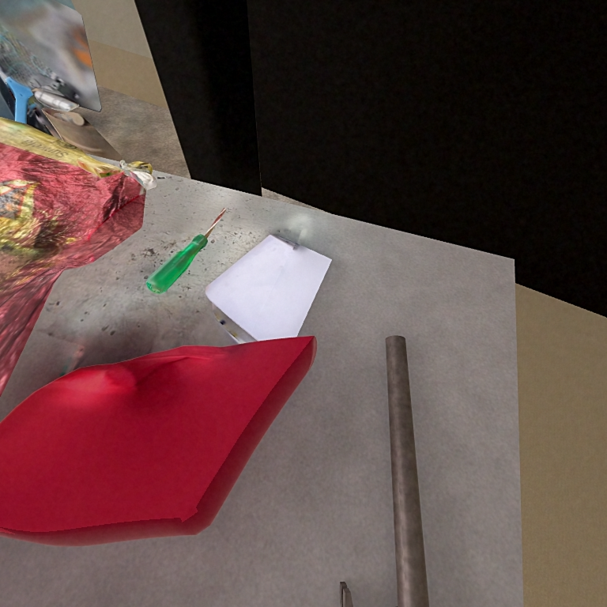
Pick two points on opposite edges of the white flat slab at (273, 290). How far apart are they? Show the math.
True span ≈ 11.6 cm
Edge pixels: (227, 269), (310, 307)
Span in pixels = √((310 - 227)² + (307 - 269)²) = 91 px
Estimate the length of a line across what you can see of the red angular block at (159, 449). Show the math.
True span ≈ 14.1 cm
Edge pixels: (149, 353), (168, 536)
Span in pixels = √((168 - 149)² + (536 - 353)²) = 184 px
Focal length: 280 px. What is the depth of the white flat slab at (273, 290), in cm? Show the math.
Depth = focal length · true span / span in pixels = 280 · 11.6 / 91 = 35.7 cm
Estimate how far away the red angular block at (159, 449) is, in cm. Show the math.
Depth = focal length · true span / span in pixels = 280 · 14.1 / 184 = 21.5 cm
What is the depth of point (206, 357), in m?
0.262
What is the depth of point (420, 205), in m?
1.519
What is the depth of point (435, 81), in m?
1.093
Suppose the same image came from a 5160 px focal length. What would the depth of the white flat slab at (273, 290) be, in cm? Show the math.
Depth = focal length · true span / span in pixels = 5160 · 11.6 / 91 = 657.8 cm
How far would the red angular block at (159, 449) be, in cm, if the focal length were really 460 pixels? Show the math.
Depth = focal length · true span / span in pixels = 460 · 14.1 / 184 = 35.2 cm
